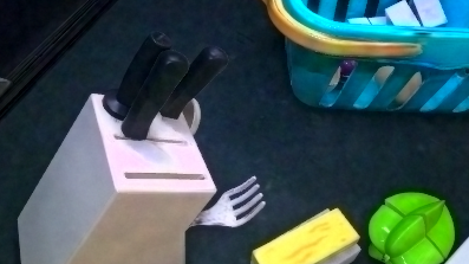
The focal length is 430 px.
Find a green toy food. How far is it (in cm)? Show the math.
Location: (402, 237)
Endpoints: (369, 255), (425, 227)
Apparent size = sqrt((425 - 369)**2 + (255 - 227)**2) = 63 px
Real size ~ 4.4 cm
Distance = focal length * real size / apparent size = 430 * 4.4 / 63 = 30.0 cm
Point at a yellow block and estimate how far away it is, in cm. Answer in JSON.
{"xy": [299, 253], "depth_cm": 29.6}
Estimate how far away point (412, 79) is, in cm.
40.2
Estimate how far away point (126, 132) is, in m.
0.24
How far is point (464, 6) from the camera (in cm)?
46.6
